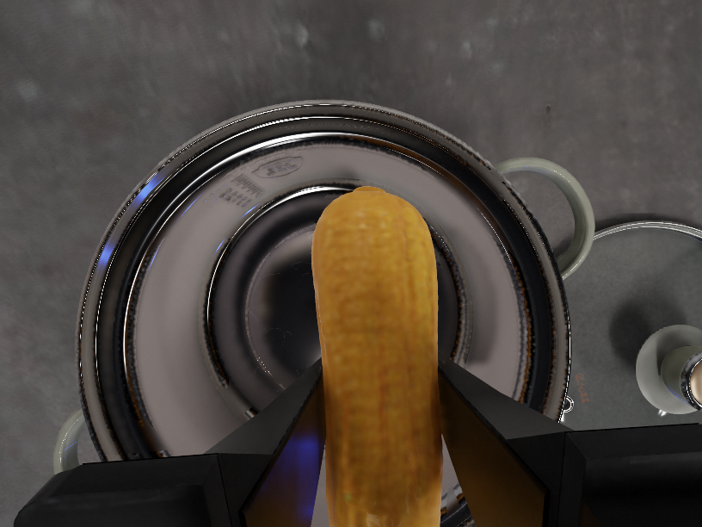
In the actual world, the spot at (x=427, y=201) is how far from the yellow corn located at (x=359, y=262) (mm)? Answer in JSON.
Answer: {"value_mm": 137}
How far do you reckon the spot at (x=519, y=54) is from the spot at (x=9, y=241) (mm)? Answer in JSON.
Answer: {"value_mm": 460}
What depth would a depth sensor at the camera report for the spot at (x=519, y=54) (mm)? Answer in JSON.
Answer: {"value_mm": 295}
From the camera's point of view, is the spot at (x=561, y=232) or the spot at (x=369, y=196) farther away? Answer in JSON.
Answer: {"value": "spot at (x=561, y=232)"}
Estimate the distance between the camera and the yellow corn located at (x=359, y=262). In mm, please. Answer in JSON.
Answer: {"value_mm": 102}
